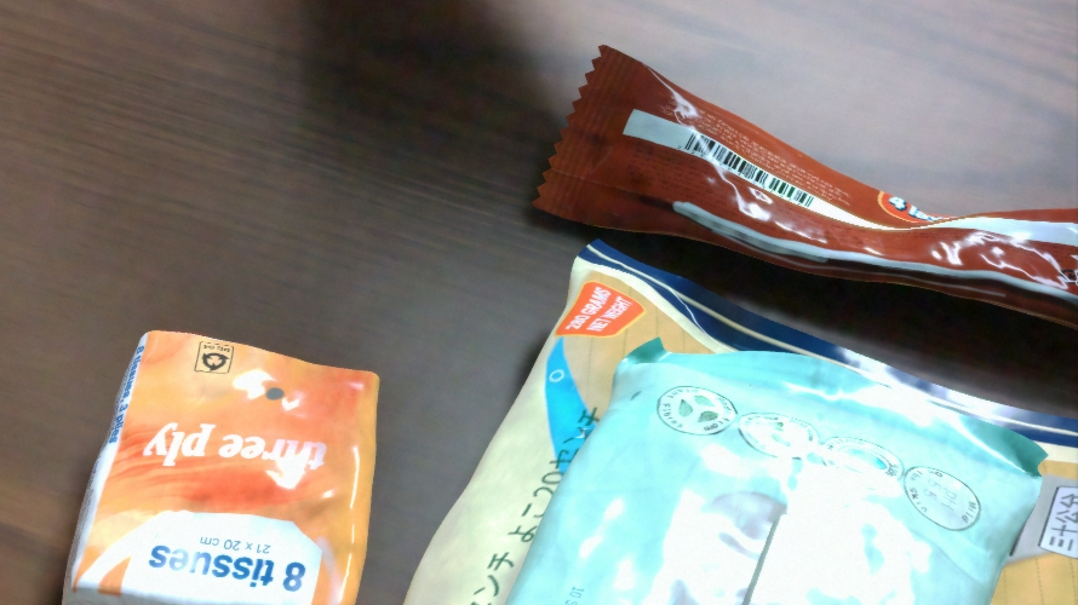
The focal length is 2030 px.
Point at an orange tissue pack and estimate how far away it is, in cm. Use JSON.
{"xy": [246, 490], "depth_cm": 39.6}
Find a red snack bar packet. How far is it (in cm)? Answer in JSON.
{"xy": [629, 156], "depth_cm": 50.5}
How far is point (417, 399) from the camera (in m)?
0.458
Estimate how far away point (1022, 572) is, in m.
0.391
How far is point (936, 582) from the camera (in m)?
0.344
